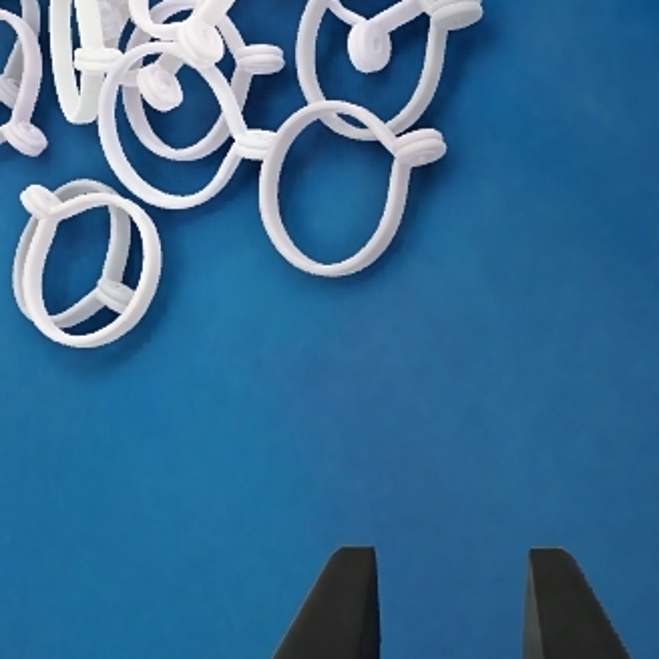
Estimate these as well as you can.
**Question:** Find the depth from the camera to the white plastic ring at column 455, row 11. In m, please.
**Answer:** 0.290 m

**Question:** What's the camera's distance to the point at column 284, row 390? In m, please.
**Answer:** 0.317 m

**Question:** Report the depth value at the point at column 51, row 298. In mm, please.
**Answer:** 373 mm

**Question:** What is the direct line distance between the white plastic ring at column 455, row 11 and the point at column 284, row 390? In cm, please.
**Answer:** 10.5 cm

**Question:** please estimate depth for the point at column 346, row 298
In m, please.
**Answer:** 0.311 m

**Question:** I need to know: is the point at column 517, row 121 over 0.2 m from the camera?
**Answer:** yes

